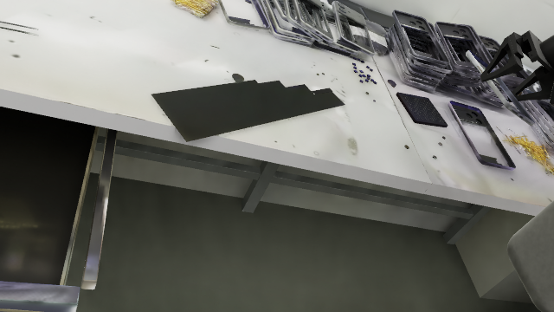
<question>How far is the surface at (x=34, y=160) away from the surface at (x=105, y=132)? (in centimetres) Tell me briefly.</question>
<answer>roughly 65.1 centimetres</answer>
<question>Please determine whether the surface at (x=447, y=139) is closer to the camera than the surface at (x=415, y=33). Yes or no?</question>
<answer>Yes.</answer>
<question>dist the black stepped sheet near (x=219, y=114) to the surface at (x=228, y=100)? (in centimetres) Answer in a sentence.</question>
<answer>The distance is about 3.8 centimetres.</answer>
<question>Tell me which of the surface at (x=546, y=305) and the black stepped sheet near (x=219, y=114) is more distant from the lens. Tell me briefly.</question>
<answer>Farther: the black stepped sheet near (x=219, y=114)</answer>
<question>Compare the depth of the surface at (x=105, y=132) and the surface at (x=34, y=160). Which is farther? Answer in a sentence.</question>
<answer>The surface at (x=105, y=132) is farther.</answer>
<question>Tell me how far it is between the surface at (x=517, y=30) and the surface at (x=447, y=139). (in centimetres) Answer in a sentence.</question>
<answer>It's about 62.7 centimetres.</answer>
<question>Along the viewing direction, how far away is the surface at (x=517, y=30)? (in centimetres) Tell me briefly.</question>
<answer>Approximately 126.4 centimetres.</answer>
